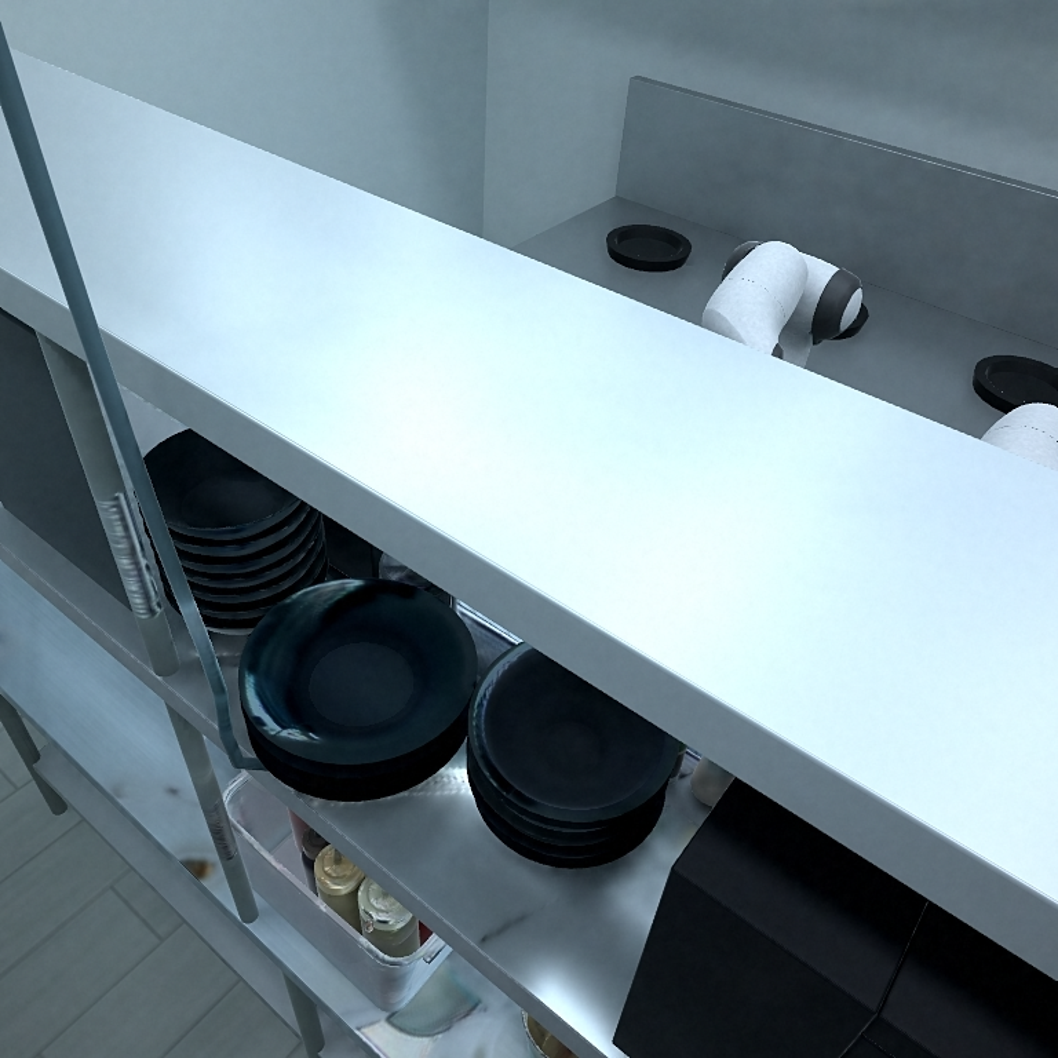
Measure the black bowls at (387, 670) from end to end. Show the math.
Physical size: about 20.8 cm
Edge pixels: (238, 670), (478, 670)
Apparent size = 478 - 238 = 240 px
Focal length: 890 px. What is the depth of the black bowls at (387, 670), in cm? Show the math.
Distance = focal length * physical size / apparent size = 890 * 20.8 / 240 = 77.1 cm
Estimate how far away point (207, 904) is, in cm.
189.1
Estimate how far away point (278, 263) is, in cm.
63.1
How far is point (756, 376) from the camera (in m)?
0.557
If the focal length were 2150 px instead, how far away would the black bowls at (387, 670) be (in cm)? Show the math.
Distance = focal length * physical size / apparent size = 2150 * 20.8 / 240 = 186.3 cm
